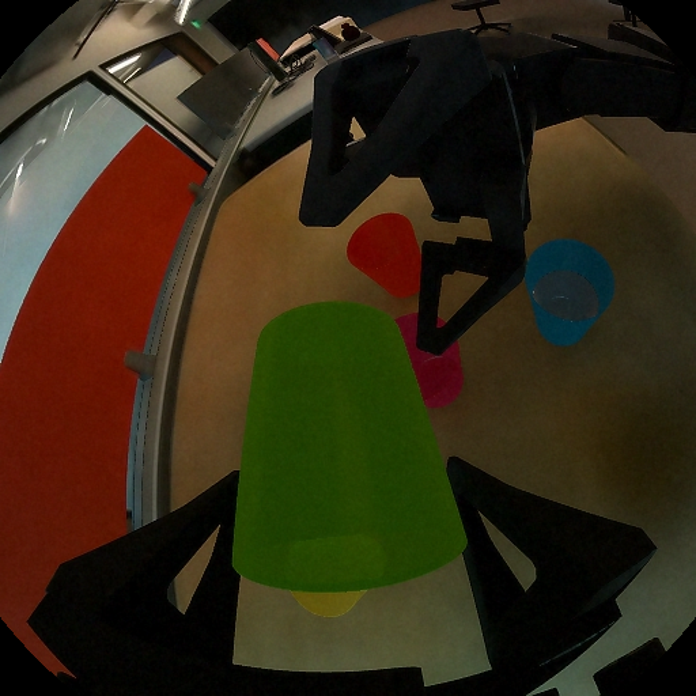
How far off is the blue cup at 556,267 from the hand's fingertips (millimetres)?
about 263 mm

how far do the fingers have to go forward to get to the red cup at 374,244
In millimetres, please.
about 293 mm

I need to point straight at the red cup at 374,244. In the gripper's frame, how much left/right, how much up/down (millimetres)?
right 46 mm and up 80 mm

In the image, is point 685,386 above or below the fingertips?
above

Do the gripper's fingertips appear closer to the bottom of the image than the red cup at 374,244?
yes

